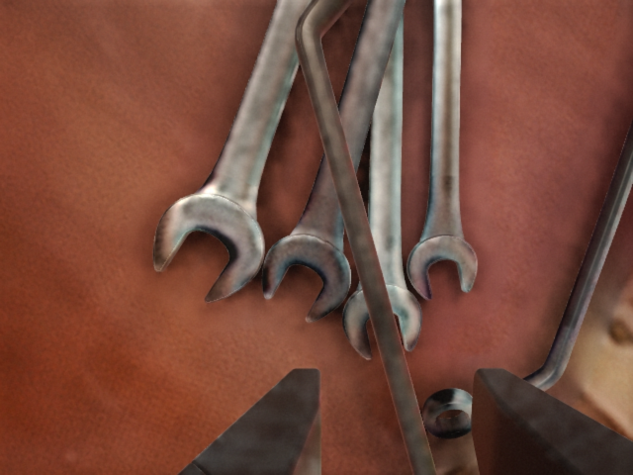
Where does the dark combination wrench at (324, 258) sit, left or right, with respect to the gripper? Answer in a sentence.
The dark combination wrench at (324, 258) is positioned to the gripper's left.

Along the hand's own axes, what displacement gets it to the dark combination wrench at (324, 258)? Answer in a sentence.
Move 1.0 cm to the left, 1.3 cm down and 9.9 cm forward.

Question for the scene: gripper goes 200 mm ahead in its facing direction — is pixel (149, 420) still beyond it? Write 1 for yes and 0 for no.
0

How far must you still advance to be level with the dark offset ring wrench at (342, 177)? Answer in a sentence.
The dark offset ring wrench at (342, 177) lies ahead of the gripper tips, along the gripper axis, by 9.1 cm.

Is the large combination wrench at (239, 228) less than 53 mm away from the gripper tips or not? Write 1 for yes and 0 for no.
0

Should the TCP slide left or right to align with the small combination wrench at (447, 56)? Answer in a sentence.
With respect to the fingers, the small combination wrench at (447, 56) is located on the right.

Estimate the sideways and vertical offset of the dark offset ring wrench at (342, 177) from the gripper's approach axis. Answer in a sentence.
Move the gripper 0.6 cm to the left and 1.2 cm up.

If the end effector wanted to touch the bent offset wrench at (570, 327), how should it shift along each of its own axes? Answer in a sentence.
It's 5.7 cm to the right, 3.0 cm down and 9.1 cm forward.

